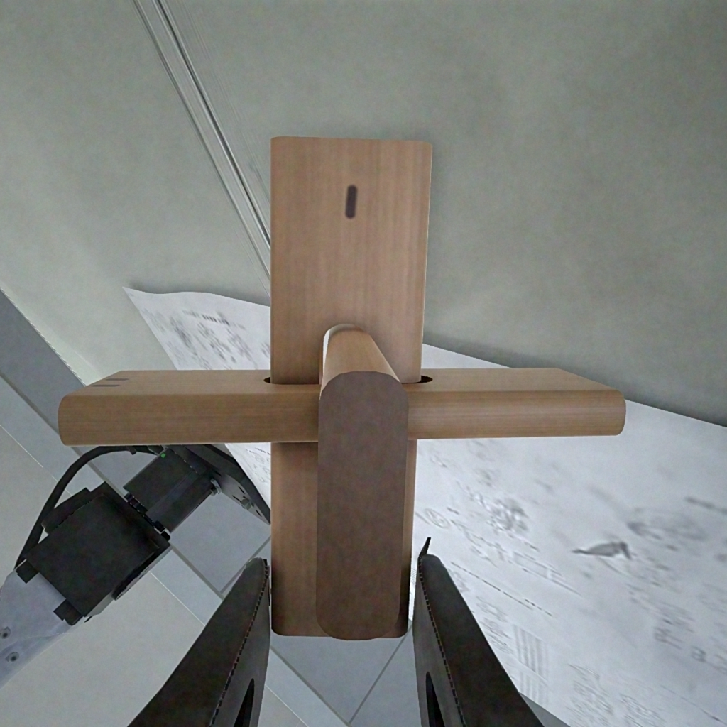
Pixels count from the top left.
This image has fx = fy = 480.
### Range to pixel x=336, y=574 in metres?
0.047 m

### How far is pixel x=264, y=630 located from pixel x=336, y=574 in metres?
0.052 m

### Distance from camera: which is greater, pixel x=231, y=724 or pixel x=719, y=503?
Pixel x=719, y=503

### Can you tell how far pixel x=405, y=354 is from the camera in metres?
0.085 m

### i need the depth for pixel x=264, y=630
Measure in metres.
0.088 m

### From the camera, how far is pixel x=206, y=678 in metres?
0.064 m

